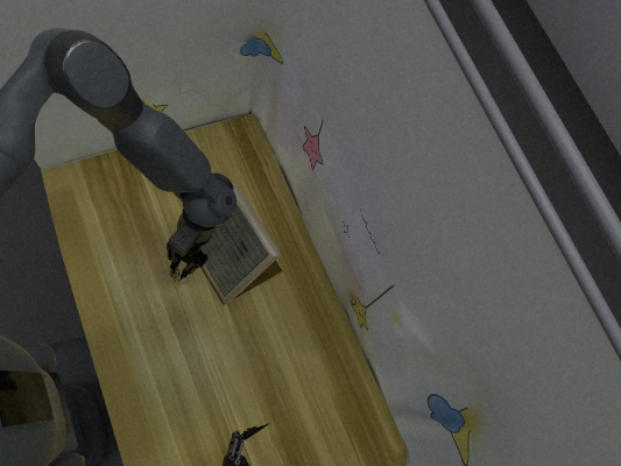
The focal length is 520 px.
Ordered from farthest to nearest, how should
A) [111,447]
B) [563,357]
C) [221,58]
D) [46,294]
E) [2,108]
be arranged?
[46,294]
[111,447]
[221,58]
[2,108]
[563,357]

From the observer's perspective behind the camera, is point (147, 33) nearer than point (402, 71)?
No

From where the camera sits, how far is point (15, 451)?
0.631 metres

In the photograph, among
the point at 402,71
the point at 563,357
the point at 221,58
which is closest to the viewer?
the point at 563,357

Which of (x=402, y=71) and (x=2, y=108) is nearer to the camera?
(x=2, y=108)

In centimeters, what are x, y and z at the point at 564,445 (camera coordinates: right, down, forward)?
(34.1, 28.6, 70.4)

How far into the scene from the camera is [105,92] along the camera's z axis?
2.419 feet

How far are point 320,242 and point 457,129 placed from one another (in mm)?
674

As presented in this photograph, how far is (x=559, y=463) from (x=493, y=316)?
214 mm

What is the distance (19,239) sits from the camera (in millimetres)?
1959

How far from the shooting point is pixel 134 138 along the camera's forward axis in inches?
32.69

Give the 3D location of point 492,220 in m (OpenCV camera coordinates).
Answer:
(0.242, -0.016, 0.698)

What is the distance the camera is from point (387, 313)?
1102 millimetres

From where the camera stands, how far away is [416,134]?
2.631 ft

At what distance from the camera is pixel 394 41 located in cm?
77.9

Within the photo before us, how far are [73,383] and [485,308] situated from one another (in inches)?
51.45

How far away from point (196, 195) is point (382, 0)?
0.470 meters

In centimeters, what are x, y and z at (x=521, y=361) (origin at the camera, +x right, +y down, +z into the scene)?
(29.7, 18.1, 73.9)

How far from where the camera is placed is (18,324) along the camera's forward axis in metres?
1.862

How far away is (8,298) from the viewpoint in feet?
6.180

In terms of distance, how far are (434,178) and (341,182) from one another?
38.0cm

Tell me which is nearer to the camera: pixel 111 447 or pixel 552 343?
pixel 552 343

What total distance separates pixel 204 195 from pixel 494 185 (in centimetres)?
52.2
